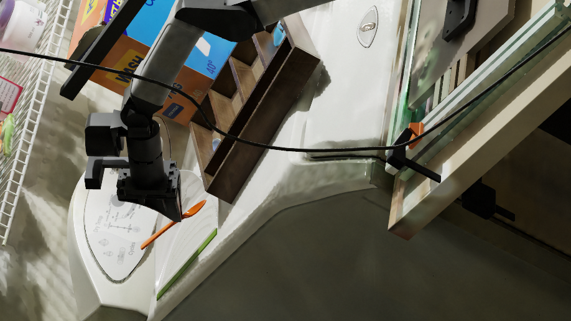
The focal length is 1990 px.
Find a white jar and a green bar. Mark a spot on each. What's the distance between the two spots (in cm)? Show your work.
White jar: pixel (23, 28), depth ~ 374.0 cm
Green bar: pixel (7, 128), depth ~ 358.0 cm
Difference in the image plane ~ 19.1 cm
Depth difference = 374.0 - 358.0 = 16.0 cm
Straight-line distance = sqrt(difference in the image plane**2 + depth difference**2) = sqrt(19.1**2 + 16.0**2) = 24.9 cm
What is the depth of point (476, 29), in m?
2.932
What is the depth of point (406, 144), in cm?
266.6
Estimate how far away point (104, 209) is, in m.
3.556
